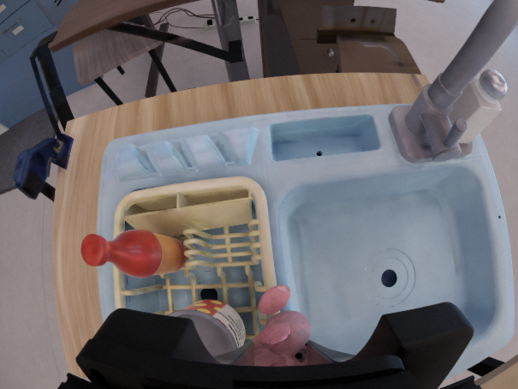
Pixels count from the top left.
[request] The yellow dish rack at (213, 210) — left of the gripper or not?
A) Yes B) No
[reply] A
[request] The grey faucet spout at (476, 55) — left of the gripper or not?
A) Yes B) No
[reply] B
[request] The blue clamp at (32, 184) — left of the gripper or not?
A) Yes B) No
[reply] A
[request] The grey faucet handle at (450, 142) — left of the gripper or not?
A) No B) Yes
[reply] A
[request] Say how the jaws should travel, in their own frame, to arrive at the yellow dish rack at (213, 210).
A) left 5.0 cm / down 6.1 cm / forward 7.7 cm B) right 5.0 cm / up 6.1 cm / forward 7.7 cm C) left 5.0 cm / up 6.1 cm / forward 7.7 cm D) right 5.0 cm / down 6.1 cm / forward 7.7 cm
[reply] C
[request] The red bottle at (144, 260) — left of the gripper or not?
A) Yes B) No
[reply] A
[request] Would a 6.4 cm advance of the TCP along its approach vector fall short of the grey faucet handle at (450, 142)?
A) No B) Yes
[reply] A
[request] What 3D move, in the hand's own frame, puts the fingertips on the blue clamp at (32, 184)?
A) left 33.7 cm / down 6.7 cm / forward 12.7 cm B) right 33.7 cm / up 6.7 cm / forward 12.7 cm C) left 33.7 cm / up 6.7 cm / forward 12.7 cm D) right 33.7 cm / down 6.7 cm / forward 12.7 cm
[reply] C
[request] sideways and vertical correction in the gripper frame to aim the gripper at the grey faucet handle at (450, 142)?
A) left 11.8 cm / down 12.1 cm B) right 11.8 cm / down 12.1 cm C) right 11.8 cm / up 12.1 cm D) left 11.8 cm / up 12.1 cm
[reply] C
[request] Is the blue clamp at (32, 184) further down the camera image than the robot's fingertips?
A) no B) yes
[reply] A
